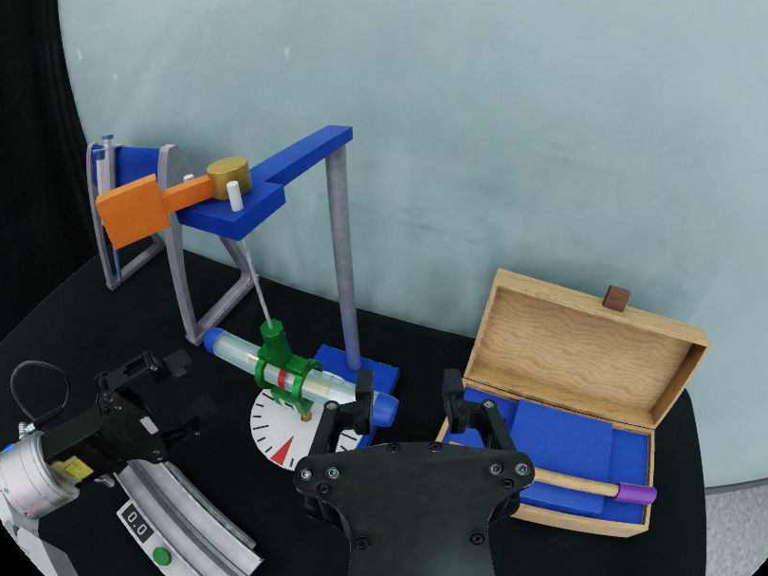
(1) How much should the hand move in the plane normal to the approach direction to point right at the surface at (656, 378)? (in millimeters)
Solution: 296 millimeters right; 114 millimeters down.
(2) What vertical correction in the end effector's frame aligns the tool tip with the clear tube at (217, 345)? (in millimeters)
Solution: 32 millimeters down.
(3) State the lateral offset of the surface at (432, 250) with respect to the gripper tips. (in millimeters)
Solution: 40 millimeters right.
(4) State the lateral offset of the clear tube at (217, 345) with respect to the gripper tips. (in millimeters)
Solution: 155 millimeters left.
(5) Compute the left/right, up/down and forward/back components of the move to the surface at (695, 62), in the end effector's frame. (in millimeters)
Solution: 274 millimeters right; 225 millimeters up; 95 millimeters forward.
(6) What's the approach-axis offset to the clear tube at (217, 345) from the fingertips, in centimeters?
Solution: ~7.1 centimeters.
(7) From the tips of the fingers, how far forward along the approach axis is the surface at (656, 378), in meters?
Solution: ~0.088 meters.
